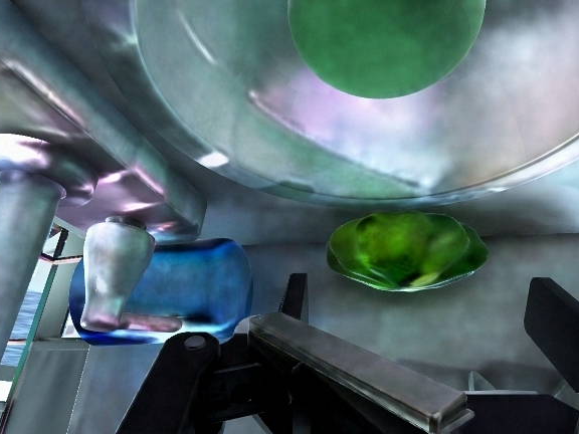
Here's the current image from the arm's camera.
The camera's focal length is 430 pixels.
**Is the green toy vegetable near <399, 259> nearer than 0.3 m to the camera or not? Reply YES or NO.**
YES

**What's the depth of the spot at pixel <571, 63> in this frame? Reply in plain English.**
Seen from the camera, the spot at pixel <571, 63> lies at a depth of 0.140 m.

**Guess how far the spot at pixel <297, 206> is from the lens. Reply in plain English.**
From the viewpoint of this photo, the spot at pixel <297, 206> is 0.209 m away.

**what depth is the spot at pixel <370, 205> at
Reply in plain English.**
The spot at pixel <370, 205> sits 0.197 m from the camera.

**Please tell me the depth of the spot at pixel <213, 189> as seen from the camera. Reply in plain English.**
The camera is separated from the spot at pixel <213, 189> by 0.199 m.

**Find the distance between the spot at pixel <418, 111> and the camera. Reply in plain English.**
By my estimate, the spot at pixel <418, 111> is 0.190 m from the camera.

**Order the spot at pixel <136, 306> and the spot at pixel <128, 414> by distance to the camera: which is closest? Reply in plain English.**
Comparing the spot at pixel <136, 306> and the spot at pixel <128, 414>, the smaller distance from the camera belongs to the spot at pixel <128, 414>.

